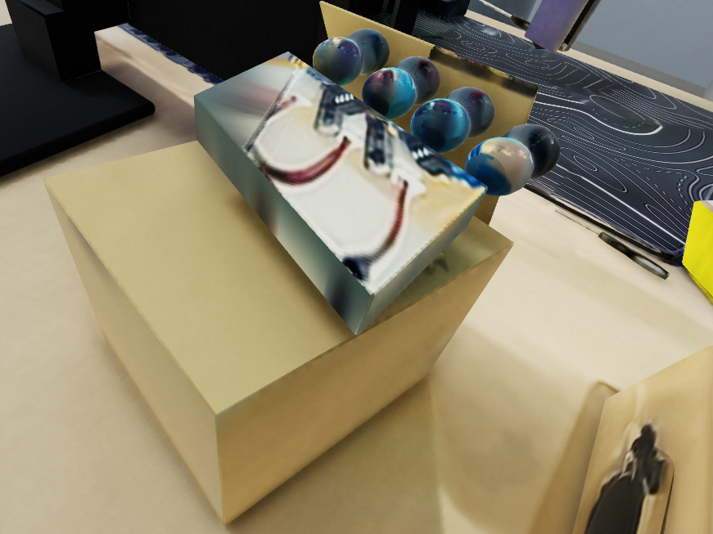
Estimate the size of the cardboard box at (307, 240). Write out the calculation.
Physical span ≈ 17.9 cm
Opposite edges: (119, 361), (536, 94)
Span in pixels = sqrt((536 - 119)^2 + (361 - 94)^2) = 495 px
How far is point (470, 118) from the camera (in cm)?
15.0
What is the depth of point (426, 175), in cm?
12.9
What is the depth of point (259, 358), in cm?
11.4
